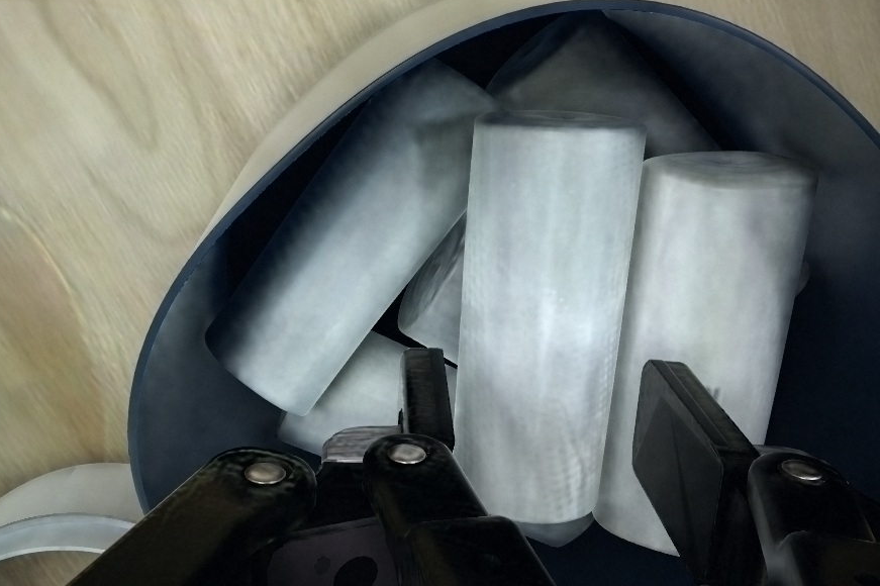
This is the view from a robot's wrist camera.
In the wrist camera view, aligning the jaws with the white cylinder at (x=558, y=270) takes a move of 4 millimetres to the right and 20 millimetres up.
The fingertips would draw even with the white cylinder at (x=558, y=270) after a forward move of 12 millimetres.
Using the gripper's own axes, the move from the fingertips to the surface at (x=4, y=99) is 121 millimetres to the left, 43 millimetres up and 77 millimetres forward.
Getting the TCP in line with the surface at (x=290, y=276) takes 47 millimetres to the left and 12 millimetres up.
